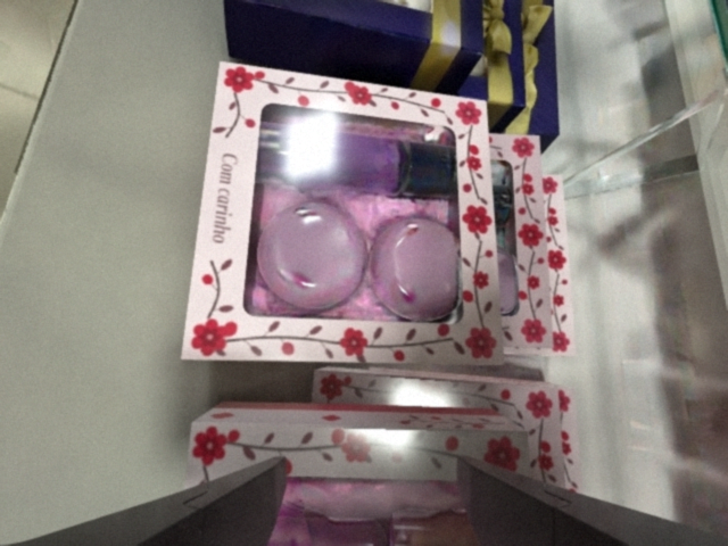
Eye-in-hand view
From where this photo was taken, how far away is the floral gift box at (309, 241) (centimetres)? Number only. 17.3
From where this photo was taken, how far away is point (539, 16) (centimetres)? Number only. 32.3
From where this photo was taken, how far away is point (358, 72) (centimetres)? Number only. 24.0
From where this photo was taken, how far away is point (242, 474) (centimetres)? Number only. 8.9
From where this photo was taken, how far away is point (534, 25) (centimetres)? Number only. 32.5
From where this photo was taken, how far away is point (449, 36) (centimetres)? Number only. 21.3
